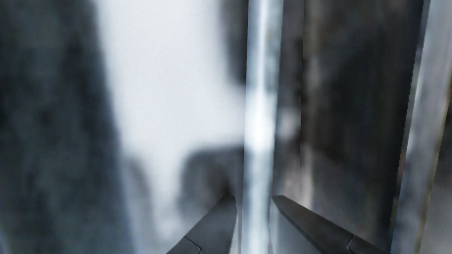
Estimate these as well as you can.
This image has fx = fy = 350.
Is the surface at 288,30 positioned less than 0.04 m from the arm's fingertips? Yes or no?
no
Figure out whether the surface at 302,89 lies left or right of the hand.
right
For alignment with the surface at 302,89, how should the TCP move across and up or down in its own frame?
right by 0.015 m, up by 0.037 m
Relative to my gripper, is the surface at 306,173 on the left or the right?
right
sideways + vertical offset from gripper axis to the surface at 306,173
right by 0.018 m, up by 0.010 m
